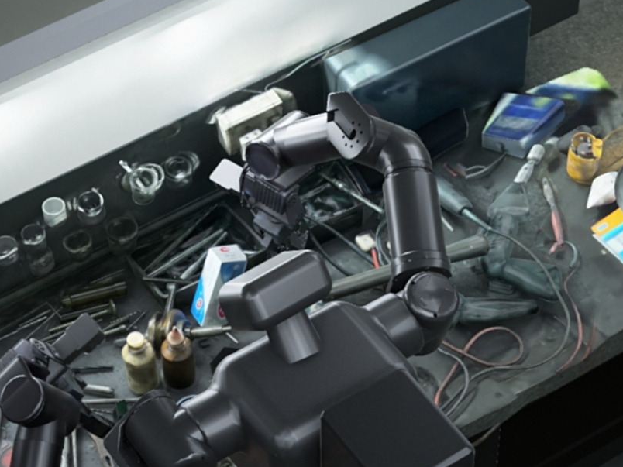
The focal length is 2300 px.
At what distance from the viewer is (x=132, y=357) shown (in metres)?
3.96

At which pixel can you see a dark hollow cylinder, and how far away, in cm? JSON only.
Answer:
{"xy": [121, 231], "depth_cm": 416.8}

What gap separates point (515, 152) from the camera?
431.2 centimetres

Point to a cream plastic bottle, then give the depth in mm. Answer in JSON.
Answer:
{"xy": [146, 372], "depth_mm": 3980}

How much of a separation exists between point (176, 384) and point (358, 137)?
665 mm

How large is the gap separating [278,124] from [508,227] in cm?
55.8

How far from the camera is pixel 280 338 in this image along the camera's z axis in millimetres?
3355

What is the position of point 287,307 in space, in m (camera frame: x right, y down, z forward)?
(-0.034, 0.108, 3.329)

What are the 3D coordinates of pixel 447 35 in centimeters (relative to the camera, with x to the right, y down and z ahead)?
(25.0, -36.4, 422.1)

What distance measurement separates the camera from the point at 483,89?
14.274 feet

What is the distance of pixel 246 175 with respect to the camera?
388.9 cm

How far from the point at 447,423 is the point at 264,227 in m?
0.88

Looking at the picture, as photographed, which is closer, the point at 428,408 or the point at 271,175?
the point at 428,408

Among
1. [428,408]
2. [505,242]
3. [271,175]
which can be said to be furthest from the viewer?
[505,242]

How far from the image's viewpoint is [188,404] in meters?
3.34

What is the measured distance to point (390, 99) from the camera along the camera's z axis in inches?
166.17

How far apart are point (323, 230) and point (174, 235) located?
0.27 meters

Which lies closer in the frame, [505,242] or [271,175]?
[271,175]

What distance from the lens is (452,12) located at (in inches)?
167.68
